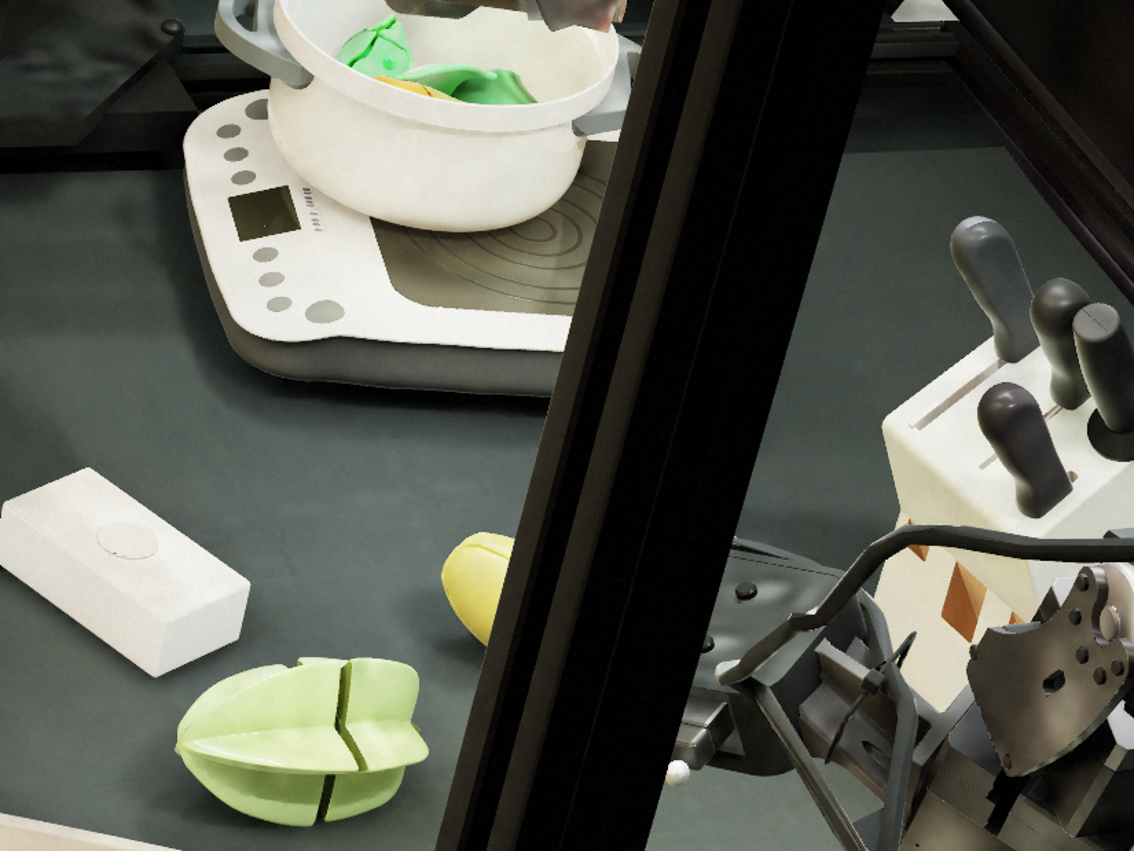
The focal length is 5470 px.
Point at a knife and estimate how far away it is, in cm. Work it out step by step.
Position in the image: (1010, 417)
Opposite edges: (999, 460), (1050, 435)
Apparent span = sqrt((1050 - 999)**2 + (460 - 435)**2) = 57 px
True span ~ 1.7 cm
Depth = focal length * true span / apparent span = 5470 * 1.7 / 57 = 163.1 cm
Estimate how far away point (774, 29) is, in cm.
64.0
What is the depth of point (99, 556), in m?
1.64
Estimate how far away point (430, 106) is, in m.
1.78
